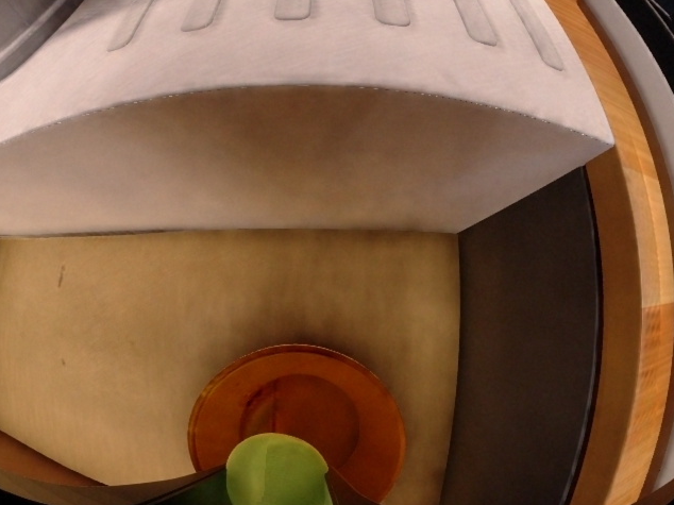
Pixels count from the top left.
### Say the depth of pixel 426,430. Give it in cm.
12

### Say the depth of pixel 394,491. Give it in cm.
11

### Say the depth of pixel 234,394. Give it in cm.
11

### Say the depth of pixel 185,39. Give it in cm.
4

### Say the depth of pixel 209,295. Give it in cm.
13

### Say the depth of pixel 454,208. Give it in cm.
10

